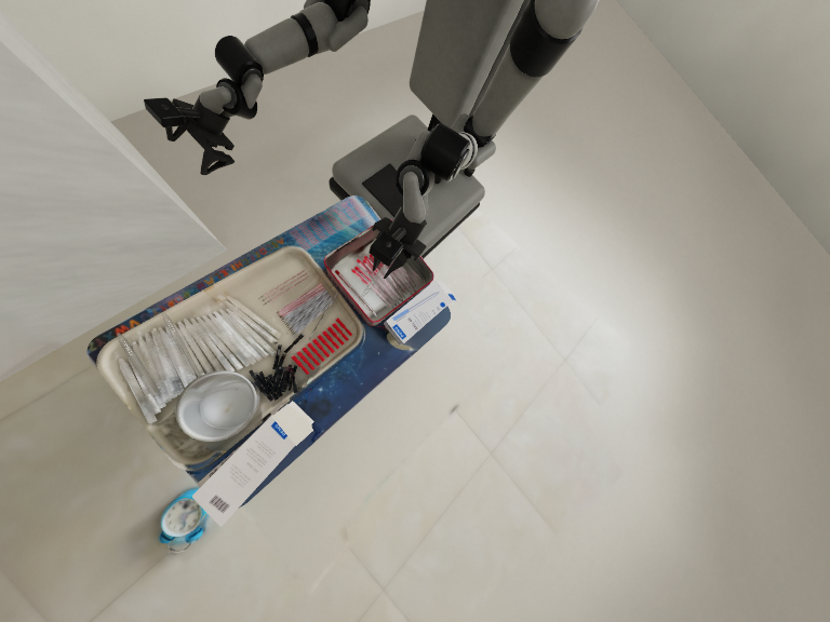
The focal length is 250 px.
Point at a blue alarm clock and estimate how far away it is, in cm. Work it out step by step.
Location: (184, 523)
Edges: (168, 504), (198, 539)
Size in pixels = sqrt((198 - 168)^2 + (539 - 504)^2) = 46 px
Real size ≈ 13.9 cm
Distance = focal length * real size / size in pixels = 250 * 13.9 / 46 = 75.5 cm
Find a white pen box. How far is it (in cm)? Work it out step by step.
Location: (437, 298)
Edges: (391, 334), (449, 288)
Size in pixels = sqrt((449 - 391)^2 + (334 - 288)^2) = 74 px
Real size ≈ 16.5 cm
Distance = focal length * real size / size in pixels = 250 * 16.5 / 74 = 55.7 cm
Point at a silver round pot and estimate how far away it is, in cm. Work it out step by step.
Location: (216, 404)
Edges: (192, 380), (241, 429)
Size in pixels = sqrt((241 - 192)^2 + (429 - 380)^2) = 69 px
Real size ≈ 11.4 cm
Distance = focal length * real size / size in pixels = 250 * 11.4 / 69 = 41.3 cm
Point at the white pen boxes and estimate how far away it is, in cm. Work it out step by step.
Location: (279, 428)
Edges: (239, 448), (267, 475)
Size in pixels = sqrt((267 - 239)^2 + (475 - 448)^2) = 39 px
Real size ≈ 6.2 cm
Distance = focal length * real size / size in pixels = 250 * 6.2 / 39 = 39.7 cm
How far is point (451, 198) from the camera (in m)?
0.99
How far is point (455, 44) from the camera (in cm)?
51.7
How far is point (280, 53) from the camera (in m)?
0.51
